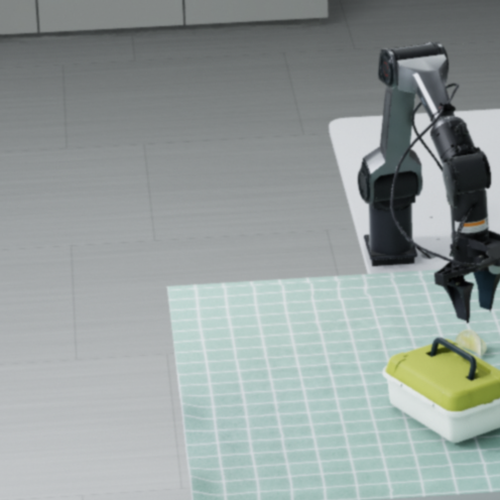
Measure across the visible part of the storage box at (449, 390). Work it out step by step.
True span ≈ 12.8 cm
Endpoints: (428, 427), (472, 353)
Span in pixels = sqrt((472 - 428)^2 + (427 - 353)^2) = 86 px
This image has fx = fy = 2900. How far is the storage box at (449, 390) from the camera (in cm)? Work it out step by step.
Depth = focal length * true span / span in pixels = 2900 * 12.8 / 86 = 431.6 cm
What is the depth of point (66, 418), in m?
5.97
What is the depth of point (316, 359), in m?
4.50
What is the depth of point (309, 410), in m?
4.35
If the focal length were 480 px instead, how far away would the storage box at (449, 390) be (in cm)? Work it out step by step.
Depth = focal length * true span / span in pixels = 480 * 12.8 / 86 = 71.4 cm
